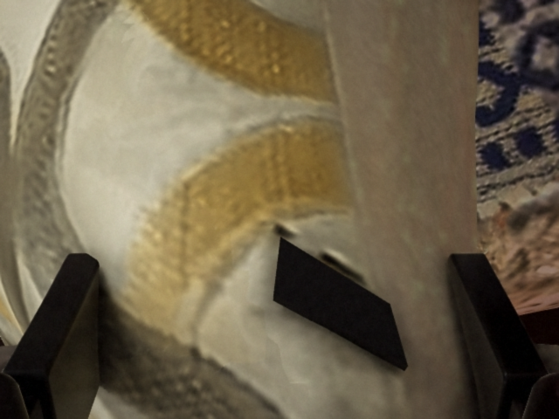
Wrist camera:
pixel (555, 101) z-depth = 38 cm
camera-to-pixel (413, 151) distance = 14 cm
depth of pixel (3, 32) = 17 cm
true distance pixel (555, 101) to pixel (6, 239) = 32 cm
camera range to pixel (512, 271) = 41 cm
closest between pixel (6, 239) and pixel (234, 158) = pixel (234, 158)
